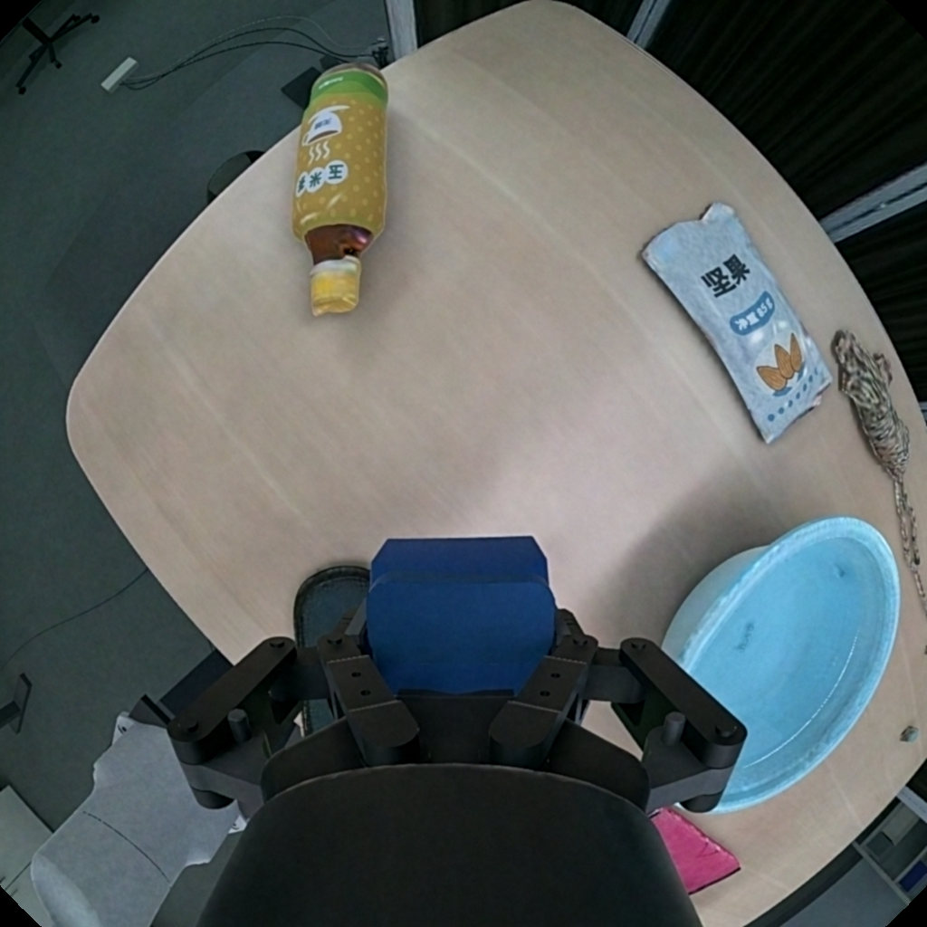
In the wrist-mounted camera's picture, how far above or below the tool's aim does the yellow tea bottle located at column 331, row 163 appear, in centimeters?
Answer: Up 25.6 centimetres.
From the wrist camera, does the yellow tea bottle located at column 331, row 163 show up left or right of the gripper?
Answer: Left.
How far in front of the end effector tip, along its axis, is the yellow tea bottle located at column 331, row 163, in centimeters?
Answer: About 7.6 centimetres.
